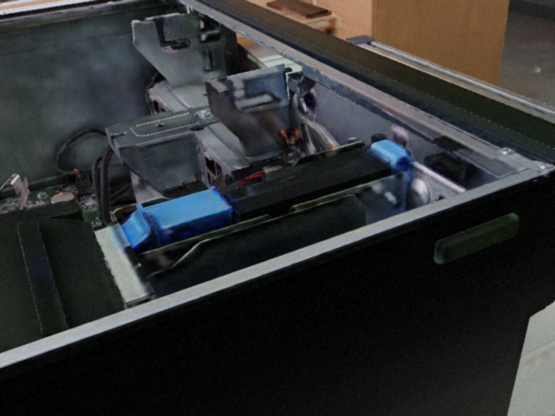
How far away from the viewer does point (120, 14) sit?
509 mm

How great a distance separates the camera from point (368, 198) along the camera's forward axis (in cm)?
22.4

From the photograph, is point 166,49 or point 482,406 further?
point 166,49

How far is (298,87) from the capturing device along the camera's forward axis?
0.35 metres

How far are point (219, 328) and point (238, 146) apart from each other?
248 millimetres

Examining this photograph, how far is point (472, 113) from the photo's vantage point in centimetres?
24.7

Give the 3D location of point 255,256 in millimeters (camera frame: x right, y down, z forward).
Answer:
(-7, 16, 202)

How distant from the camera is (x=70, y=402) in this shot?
0.493 feet

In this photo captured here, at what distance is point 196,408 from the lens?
0.17 metres

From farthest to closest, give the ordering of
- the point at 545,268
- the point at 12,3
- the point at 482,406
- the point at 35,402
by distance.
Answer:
the point at 12,3 > the point at 482,406 > the point at 545,268 > the point at 35,402

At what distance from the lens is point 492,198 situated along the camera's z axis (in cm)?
19.2

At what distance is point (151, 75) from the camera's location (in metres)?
0.55

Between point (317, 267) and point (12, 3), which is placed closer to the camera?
point (317, 267)

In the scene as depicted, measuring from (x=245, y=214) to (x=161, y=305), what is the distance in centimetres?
5.9

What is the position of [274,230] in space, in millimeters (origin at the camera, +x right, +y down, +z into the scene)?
(-1, 8, 201)

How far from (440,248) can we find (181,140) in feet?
0.91

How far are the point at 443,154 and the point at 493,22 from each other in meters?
1.23
